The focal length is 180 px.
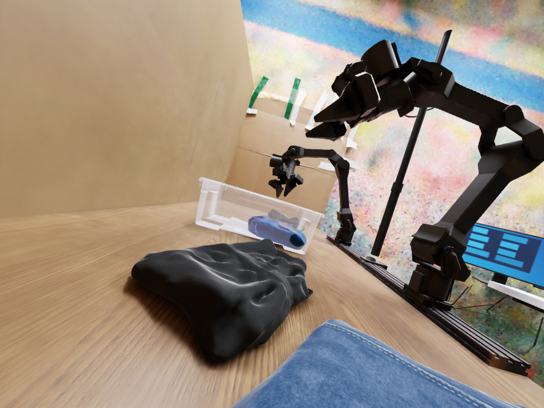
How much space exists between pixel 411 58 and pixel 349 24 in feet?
5.133

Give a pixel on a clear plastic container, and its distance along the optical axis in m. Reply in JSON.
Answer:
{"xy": [275, 218], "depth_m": 0.546}

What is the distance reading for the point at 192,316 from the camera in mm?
171

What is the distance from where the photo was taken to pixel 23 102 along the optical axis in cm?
25.5

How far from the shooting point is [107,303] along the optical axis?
0.179 meters

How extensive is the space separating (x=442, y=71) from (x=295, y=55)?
141.0cm

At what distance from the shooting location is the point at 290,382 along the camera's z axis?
0.359ft

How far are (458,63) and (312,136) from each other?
6.286 feet

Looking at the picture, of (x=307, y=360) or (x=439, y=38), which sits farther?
(x=439, y=38)

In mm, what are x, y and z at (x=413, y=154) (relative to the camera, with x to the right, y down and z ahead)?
(1119, -390, 1465)

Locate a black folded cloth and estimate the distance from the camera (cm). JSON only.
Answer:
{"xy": [212, 293], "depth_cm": 16.5}

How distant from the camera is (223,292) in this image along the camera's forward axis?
0.531 ft

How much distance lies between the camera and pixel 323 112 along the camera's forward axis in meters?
0.348

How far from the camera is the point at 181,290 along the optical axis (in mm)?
178

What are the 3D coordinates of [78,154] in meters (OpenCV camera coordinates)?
(-0.360, -0.092, 0.343)

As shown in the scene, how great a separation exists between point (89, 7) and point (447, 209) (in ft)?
6.900

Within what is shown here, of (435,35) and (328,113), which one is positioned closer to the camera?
(328,113)

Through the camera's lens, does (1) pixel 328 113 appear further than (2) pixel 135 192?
No

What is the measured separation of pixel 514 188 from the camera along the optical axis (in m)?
1.475
